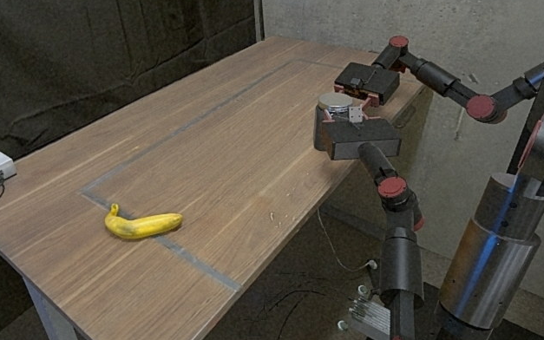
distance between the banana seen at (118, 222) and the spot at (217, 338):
38 inches
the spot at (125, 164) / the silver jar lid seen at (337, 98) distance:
22 inches
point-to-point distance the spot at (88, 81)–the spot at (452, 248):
66 inches
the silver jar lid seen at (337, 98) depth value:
41 inches
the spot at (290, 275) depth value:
74 inches
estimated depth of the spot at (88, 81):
45 inches
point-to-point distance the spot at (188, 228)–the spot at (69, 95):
24 inches
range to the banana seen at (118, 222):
31 inches
